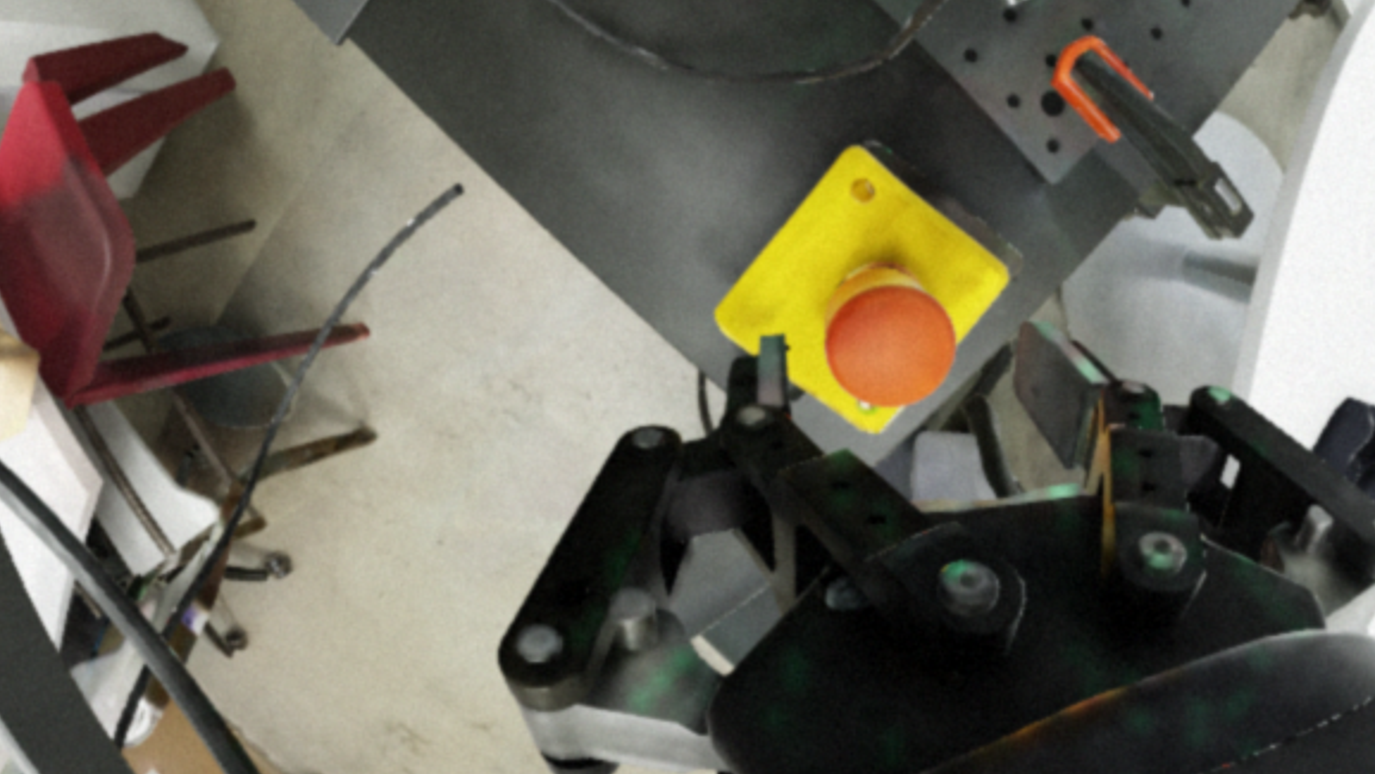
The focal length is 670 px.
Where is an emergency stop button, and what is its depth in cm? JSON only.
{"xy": [885, 348], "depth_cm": 17.8}
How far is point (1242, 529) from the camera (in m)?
0.094
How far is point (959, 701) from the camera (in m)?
0.061
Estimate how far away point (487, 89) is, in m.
0.262
